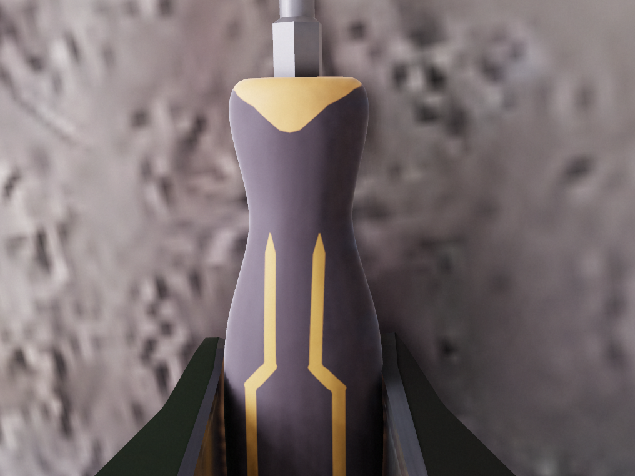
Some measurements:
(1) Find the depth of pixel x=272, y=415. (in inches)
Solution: 5.4 inches
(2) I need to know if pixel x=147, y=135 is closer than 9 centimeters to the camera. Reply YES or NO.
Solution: NO
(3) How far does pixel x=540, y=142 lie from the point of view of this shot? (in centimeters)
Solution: 14.9 centimeters
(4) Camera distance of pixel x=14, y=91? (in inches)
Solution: 6.9 inches
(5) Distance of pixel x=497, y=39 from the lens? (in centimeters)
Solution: 14.7 centimeters
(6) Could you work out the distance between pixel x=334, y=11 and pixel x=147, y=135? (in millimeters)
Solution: 50 millimeters
